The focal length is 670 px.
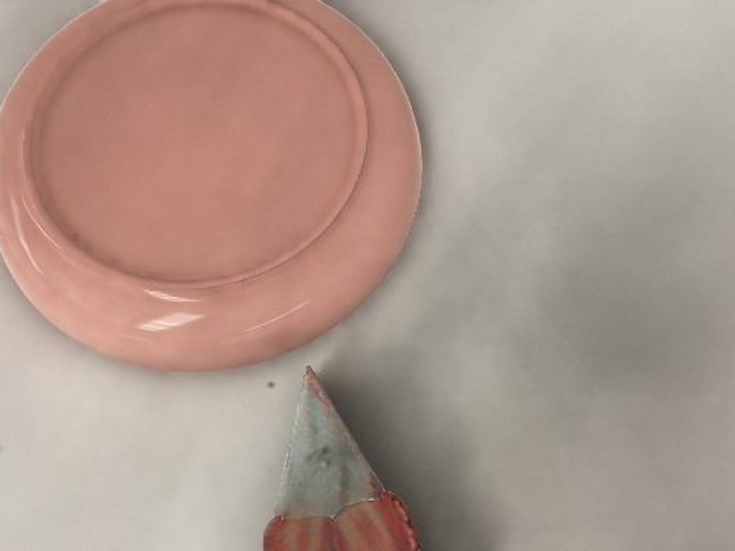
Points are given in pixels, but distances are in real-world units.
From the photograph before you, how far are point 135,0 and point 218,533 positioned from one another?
0.239 metres

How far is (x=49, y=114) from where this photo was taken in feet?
0.922

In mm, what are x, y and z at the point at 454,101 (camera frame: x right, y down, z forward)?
(41, -84, 324)

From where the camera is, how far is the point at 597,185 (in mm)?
312

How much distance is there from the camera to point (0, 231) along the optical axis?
0.878ft

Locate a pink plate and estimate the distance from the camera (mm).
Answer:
[115,196], 269 mm

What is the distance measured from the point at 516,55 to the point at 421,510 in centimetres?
22.0

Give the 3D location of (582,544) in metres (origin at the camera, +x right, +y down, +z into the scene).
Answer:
(0.081, 0.102, 0.258)

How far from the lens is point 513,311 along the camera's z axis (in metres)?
0.289

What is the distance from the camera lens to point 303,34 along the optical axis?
0.988 feet

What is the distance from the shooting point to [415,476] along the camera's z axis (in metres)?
0.263

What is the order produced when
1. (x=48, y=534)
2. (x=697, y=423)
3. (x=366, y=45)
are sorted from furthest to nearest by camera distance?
1. (x=366, y=45)
2. (x=697, y=423)
3. (x=48, y=534)

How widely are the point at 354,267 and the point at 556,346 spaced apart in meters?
0.092

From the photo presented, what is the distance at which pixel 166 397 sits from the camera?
26.8cm

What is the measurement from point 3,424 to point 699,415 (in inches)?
11.07

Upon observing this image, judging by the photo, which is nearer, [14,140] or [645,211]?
[14,140]

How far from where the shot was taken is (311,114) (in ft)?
0.941

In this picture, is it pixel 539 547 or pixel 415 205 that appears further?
pixel 415 205
